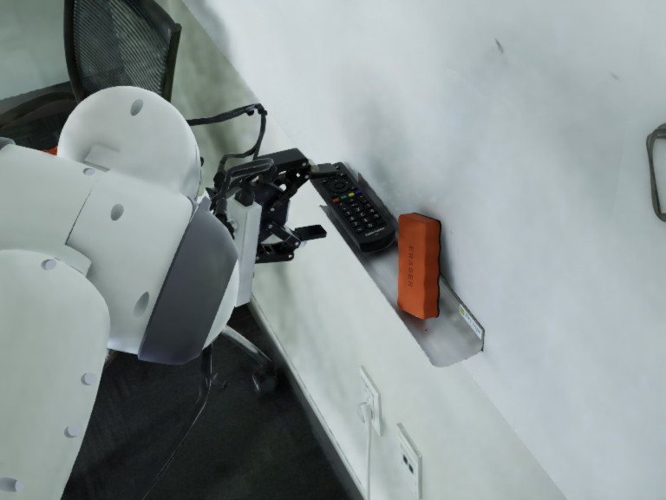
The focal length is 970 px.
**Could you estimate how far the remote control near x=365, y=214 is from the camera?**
Around 120cm.

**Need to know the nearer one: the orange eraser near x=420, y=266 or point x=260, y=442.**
The orange eraser near x=420, y=266.

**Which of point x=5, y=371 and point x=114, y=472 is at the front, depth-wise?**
Point x=5, y=371.

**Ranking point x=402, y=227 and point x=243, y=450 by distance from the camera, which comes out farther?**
Point x=243, y=450.

